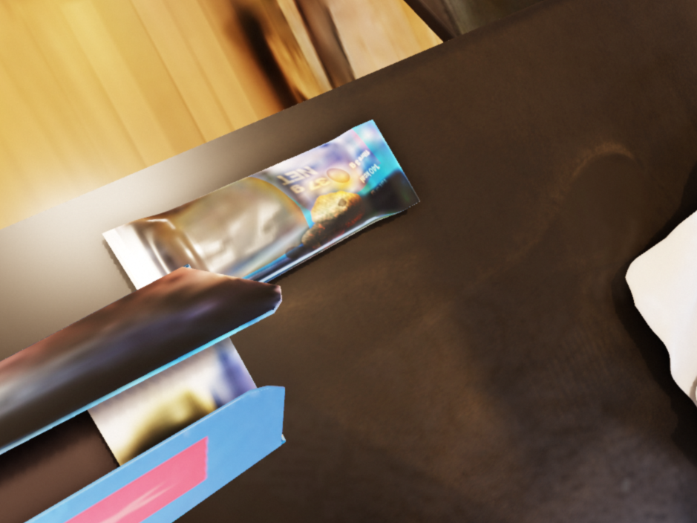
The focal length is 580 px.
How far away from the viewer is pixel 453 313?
30.0cm

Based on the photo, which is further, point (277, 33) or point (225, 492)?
point (277, 33)

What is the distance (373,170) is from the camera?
0.27 metres

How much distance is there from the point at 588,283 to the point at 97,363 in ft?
1.04

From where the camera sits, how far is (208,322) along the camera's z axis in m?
0.08

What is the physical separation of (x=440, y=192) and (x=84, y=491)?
25.2 cm

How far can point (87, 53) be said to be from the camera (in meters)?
0.95

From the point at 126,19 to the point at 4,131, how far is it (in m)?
0.28

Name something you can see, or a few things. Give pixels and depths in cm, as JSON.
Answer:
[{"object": "shiny snack packet", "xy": [257, 232], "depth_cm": 24.0}]

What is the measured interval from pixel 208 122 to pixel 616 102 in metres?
0.79

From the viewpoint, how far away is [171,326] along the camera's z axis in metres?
0.08

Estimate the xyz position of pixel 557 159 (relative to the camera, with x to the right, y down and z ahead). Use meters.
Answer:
(0.123, -0.060, 0.341)

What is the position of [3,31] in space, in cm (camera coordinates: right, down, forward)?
(-53.9, -35.9, 90.0)

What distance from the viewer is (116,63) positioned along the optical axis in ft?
3.17

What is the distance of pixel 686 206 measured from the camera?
0.39 metres

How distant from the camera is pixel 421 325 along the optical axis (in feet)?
0.96

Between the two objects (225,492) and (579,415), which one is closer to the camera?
(225,492)

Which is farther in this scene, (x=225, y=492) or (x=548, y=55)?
(x=548, y=55)
